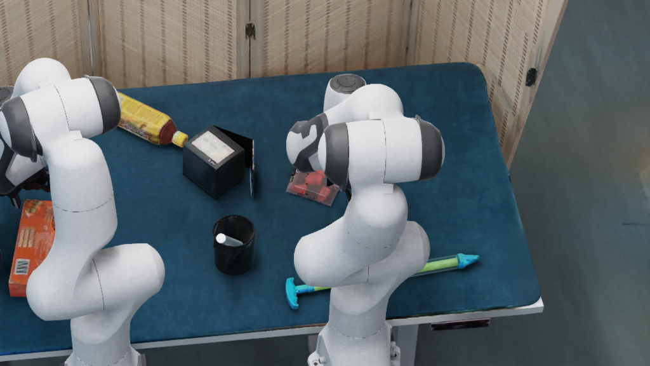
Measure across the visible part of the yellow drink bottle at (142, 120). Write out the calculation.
Actual span ~ 6.8 cm
Opposite edges: (136, 134), (149, 106)
Apparent span = sqrt((149 - 136)**2 + (134 - 106)**2) = 31 px
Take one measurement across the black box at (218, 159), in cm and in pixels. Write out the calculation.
Actual span ~ 15.3 cm
Opposite edges: (218, 127), (218, 198)
Apparent span = 198 - 127 = 71 px
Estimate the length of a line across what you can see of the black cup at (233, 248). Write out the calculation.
Actual span ~ 12.7 cm
Opposite edges: (233, 214), (233, 275)
Apparent span = 275 - 214 = 61 px
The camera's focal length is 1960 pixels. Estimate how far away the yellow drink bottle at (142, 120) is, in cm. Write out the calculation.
Distance from the camera = focal length * actual span / apparent span = 1960 * 6.8 / 31 = 429.9 cm
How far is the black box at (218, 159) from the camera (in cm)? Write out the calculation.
Distance from the camera = focal length * actual span / apparent span = 1960 * 15.3 / 71 = 422.4 cm
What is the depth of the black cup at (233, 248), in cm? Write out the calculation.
Distance from the camera = focal length * actual span / apparent span = 1960 * 12.7 / 61 = 408.1 cm
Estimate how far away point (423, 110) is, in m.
4.401
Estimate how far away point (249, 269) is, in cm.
408.9
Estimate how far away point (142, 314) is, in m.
4.004
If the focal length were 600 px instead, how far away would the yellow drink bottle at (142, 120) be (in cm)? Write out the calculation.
Distance from the camera = focal length * actual span / apparent span = 600 * 6.8 / 31 = 131.6 cm
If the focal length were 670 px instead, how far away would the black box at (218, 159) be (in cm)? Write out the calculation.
Distance from the camera = focal length * actual span / apparent span = 670 * 15.3 / 71 = 144.4 cm
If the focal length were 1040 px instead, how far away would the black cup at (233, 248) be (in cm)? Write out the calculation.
Distance from the camera = focal length * actual span / apparent span = 1040 * 12.7 / 61 = 216.5 cm
